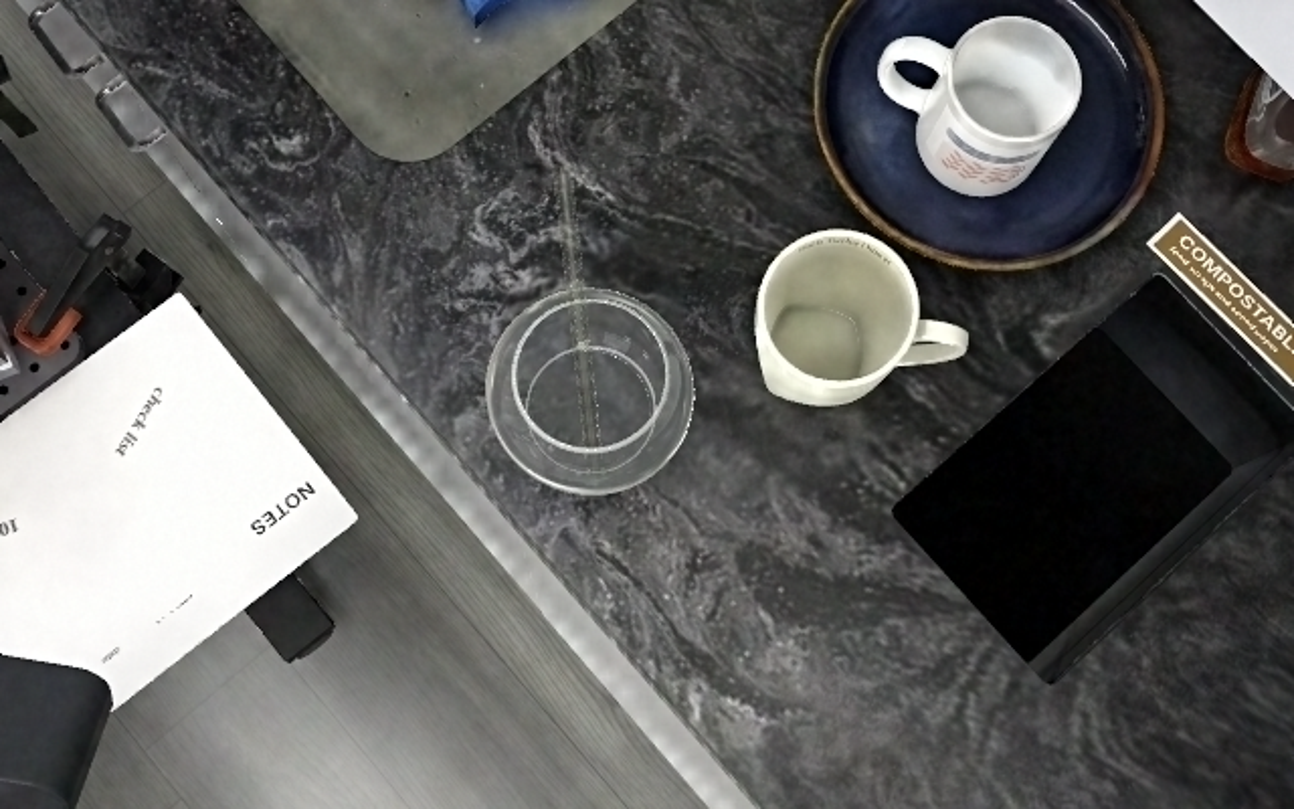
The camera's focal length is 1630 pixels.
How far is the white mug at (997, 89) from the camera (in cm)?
105.0
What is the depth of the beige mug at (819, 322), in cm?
94.1
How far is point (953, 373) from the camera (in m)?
1.042
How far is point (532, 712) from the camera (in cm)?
183.9
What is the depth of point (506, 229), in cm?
105.2
